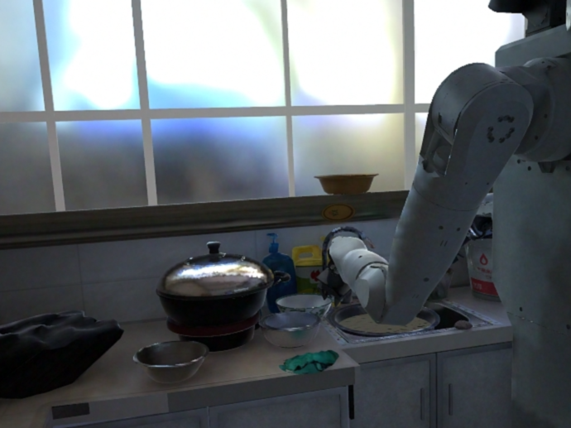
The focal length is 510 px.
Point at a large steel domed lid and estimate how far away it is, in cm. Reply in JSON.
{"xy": [188, 279], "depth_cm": 138.6}
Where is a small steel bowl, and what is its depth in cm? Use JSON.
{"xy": [166, 355], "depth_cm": 136.2}
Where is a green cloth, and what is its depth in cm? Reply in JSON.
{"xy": [309, 359], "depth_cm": 131.8}
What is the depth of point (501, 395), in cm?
160.4
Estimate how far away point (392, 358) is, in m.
1.494
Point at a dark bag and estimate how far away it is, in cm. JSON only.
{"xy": [21, 348], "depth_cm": 122.3}
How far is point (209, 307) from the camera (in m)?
1.373
